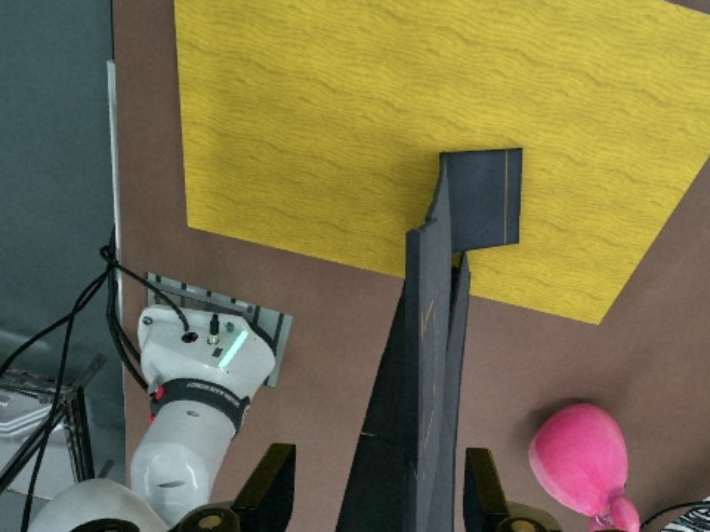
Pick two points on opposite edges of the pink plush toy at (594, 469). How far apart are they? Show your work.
Physical span: about 15.0 cm
Edges: (538, 480), (626, 464)
Apparent span = sqrt((626 - 538)^2 + (480 - 464)^2) = 89 px
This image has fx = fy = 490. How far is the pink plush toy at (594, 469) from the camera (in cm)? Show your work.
Depth = focal length * physical span / apparent span = 490 * 15.0 / 89 = 82.6 cm
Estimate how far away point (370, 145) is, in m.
0.511
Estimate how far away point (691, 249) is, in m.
0.666
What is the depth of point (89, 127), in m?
1.432
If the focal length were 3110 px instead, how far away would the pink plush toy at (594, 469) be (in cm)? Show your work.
Depth = focal length * physical span / apparent span = 3110 * 15.0 / 89 = 524.2 cm
